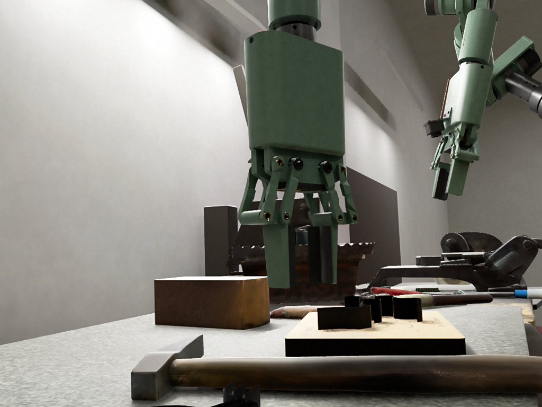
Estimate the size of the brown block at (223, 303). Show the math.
True size ≈ 17.1 cm
Endpoints: (154, 303), (269, 303)
Size in the image = 269 - 154 = 115 px
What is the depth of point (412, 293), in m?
1.067
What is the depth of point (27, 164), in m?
0.766
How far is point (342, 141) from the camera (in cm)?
44.9
